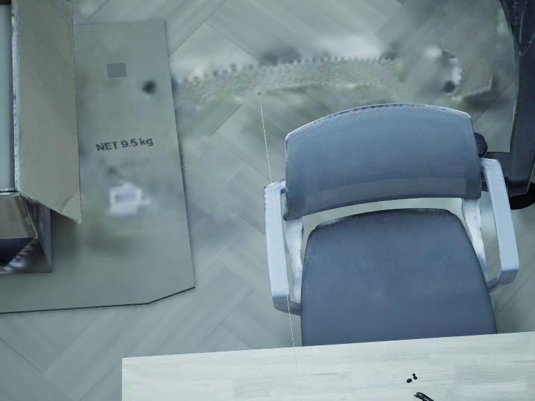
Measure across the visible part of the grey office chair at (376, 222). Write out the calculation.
Physical size ≈ 59.0 cm
Edges: (265, 230), (511, 214)
Size in pixels = sqrt((511 - 265)^2 + (230 - 214)^2) = 247 px
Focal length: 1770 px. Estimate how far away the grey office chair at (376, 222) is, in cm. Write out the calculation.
Depth = focal length * physical size / size in pixels = 1770 * 59.0 / 247 = 422.8 cm
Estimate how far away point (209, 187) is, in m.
5.09
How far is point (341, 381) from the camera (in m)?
4.04
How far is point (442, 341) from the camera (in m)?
4.07
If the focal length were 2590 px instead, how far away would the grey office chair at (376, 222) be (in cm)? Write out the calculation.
Depth = focal length * physical size / size in pixels = 2590 * 59.0 / 247 = 618.7 cm
